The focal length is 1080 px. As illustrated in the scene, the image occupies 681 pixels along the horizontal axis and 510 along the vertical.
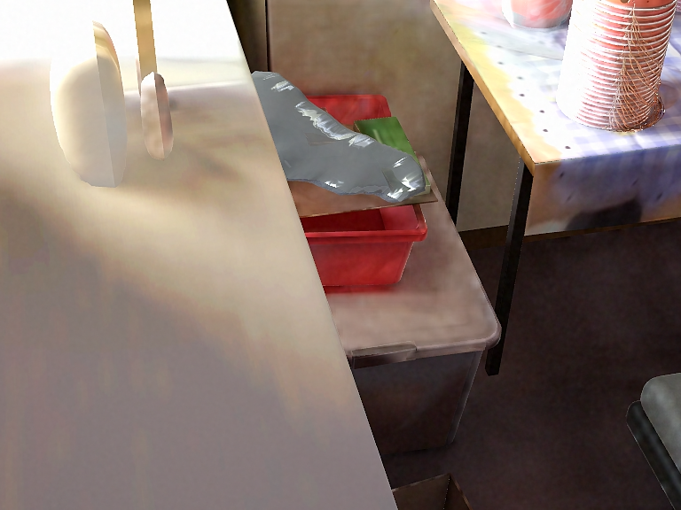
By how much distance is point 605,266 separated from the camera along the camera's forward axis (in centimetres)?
266.9

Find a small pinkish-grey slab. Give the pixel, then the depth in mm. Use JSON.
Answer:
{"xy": [156, 144], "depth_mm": 1245}

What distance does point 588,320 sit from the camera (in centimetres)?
252.6

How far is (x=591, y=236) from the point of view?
2753mm

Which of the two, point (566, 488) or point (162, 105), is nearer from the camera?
point (162, 105)

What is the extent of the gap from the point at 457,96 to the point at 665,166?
0.603 metres

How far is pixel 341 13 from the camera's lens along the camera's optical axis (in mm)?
2170

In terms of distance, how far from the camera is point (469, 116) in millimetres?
2345

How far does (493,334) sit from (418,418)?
0.270 m

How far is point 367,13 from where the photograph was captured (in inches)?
85.98

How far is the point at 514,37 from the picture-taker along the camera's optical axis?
2068 mm

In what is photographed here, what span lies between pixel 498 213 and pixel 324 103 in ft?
1.977

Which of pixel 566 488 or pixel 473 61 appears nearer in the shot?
pixel 473 61

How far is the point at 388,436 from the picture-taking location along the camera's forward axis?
7.102 feet

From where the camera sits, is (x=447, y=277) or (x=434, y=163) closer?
(x=447, y=277)

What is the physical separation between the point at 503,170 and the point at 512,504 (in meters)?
0.808

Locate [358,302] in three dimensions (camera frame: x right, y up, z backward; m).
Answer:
(0.034, -0.089, -2.033)

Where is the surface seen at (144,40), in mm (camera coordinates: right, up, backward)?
(-230, 252, -1267)

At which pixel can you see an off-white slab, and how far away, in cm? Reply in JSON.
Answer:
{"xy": [76, 112], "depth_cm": 121.1}
